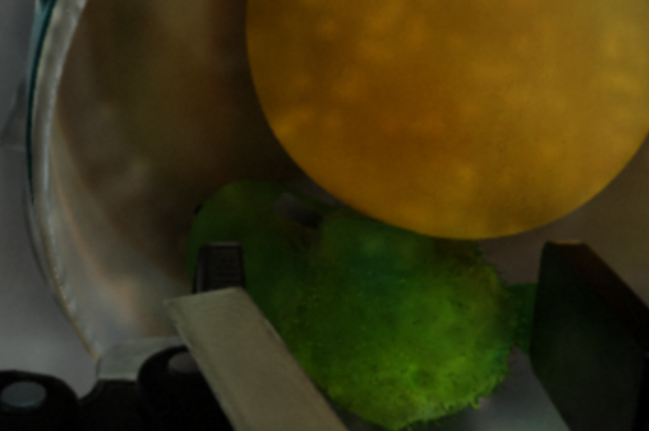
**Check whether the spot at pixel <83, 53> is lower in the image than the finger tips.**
no

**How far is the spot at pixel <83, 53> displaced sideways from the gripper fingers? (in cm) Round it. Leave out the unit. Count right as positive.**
-5

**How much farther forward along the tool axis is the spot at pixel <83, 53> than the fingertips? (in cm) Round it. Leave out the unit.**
4

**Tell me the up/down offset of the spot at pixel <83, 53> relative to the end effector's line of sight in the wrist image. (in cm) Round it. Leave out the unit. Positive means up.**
3

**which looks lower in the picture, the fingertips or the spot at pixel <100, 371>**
the spot at pixel <100, 371>

